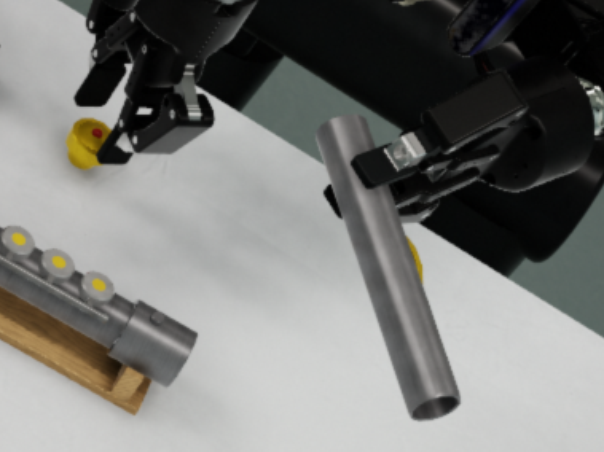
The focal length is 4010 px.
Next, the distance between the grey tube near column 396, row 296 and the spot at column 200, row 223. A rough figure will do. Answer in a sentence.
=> distance from the grey tube near column 396, row 296 to the spot at column 200, row 223 is roughly 1 ft
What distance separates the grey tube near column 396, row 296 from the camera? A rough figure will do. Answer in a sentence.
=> The image puts the grey tube near column 396, row 296 at a depth of 8 ft.
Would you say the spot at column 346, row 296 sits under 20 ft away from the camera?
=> Yes.
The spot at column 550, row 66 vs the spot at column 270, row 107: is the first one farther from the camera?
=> No.
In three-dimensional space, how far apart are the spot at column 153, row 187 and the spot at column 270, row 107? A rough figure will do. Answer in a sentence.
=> Taking depth into account, the spot at column 153, row 187 and the spot at column 270, row 107 are 4 ft apart.
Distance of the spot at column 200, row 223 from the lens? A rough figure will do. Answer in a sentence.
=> The z-distance from the camera to the spot at column 200, row 223 is 8 ft.
